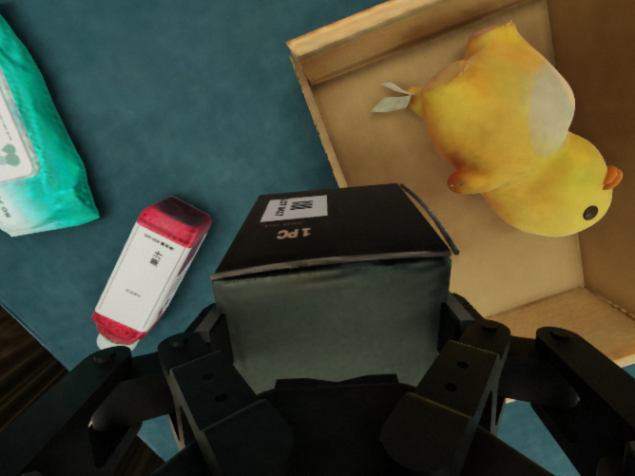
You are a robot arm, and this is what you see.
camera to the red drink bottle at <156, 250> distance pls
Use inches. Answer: It's about 12.7 inches away.
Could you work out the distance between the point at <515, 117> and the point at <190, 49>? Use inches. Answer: About 11.8 inches.
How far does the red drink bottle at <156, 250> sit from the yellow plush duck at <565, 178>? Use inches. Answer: approx 14.6 inches
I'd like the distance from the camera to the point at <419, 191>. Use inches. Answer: Depth: 14.0 inches.
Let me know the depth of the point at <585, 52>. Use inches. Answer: It's roughly 10.6 inches from the lens.
